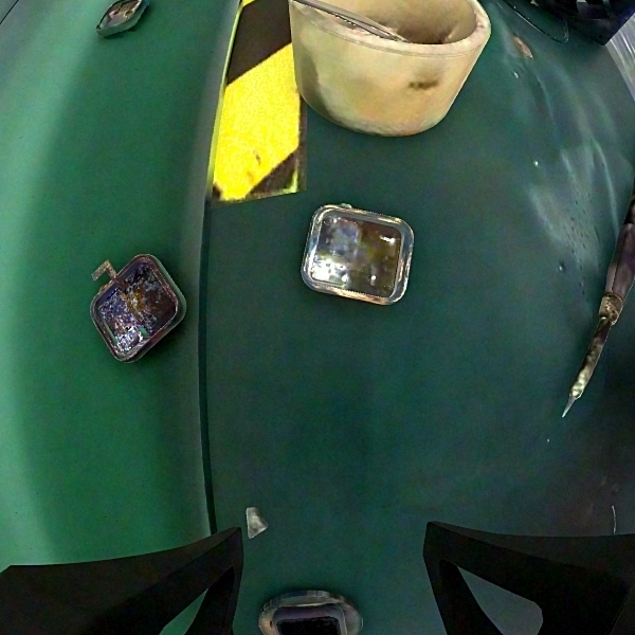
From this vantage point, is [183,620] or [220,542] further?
[183,620]

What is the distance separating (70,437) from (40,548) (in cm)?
11.1

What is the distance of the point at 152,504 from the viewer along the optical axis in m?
0.135

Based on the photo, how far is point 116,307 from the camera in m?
0.134

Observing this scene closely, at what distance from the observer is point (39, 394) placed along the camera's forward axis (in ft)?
0.452

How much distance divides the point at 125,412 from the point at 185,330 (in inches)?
2.08

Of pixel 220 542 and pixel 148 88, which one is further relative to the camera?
pixel 148 88

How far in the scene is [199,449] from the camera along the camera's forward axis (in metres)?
0.137

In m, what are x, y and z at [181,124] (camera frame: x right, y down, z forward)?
(-0.072, -0.103, 0.146)

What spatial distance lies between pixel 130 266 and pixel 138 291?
0.012 metres

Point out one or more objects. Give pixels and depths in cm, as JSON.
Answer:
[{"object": "soldering iron", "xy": [617, 291], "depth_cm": 12.5}]

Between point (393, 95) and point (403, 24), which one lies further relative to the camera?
point (403, 24)

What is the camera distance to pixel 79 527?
0.133 metres

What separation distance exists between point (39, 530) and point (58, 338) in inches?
5.49

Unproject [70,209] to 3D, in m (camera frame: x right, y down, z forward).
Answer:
(-0.139, -0.061, 0.144)

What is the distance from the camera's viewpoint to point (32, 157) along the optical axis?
14.6 centimetres

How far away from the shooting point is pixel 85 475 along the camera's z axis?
0.445ft

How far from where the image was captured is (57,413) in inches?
5.41
